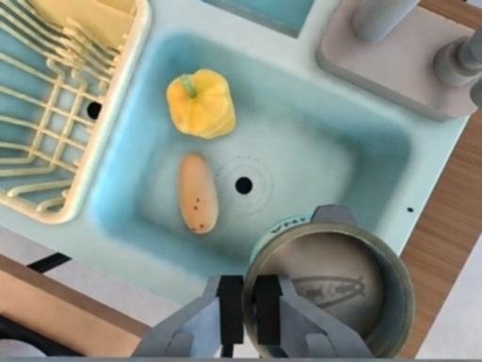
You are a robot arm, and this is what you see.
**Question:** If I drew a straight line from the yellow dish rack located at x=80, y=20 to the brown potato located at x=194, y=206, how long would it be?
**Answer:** 180 millimeters.

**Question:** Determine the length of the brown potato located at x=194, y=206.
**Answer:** 74 millimeters.

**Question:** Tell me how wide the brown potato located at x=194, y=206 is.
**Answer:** 33 millimeters.

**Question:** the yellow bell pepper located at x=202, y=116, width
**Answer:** 48 millimeters.

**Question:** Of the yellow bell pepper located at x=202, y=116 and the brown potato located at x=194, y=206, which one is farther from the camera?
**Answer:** The brown potato.

